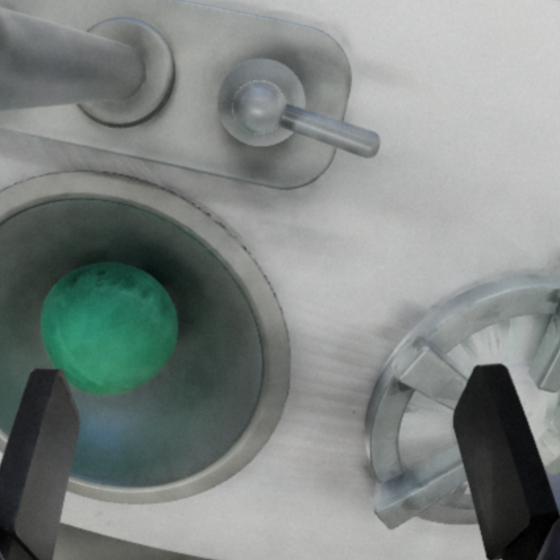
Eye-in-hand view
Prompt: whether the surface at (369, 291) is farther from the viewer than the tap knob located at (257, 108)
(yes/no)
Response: yes

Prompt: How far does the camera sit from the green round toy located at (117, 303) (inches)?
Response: 8.9in

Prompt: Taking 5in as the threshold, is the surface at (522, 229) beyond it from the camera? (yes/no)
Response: yes

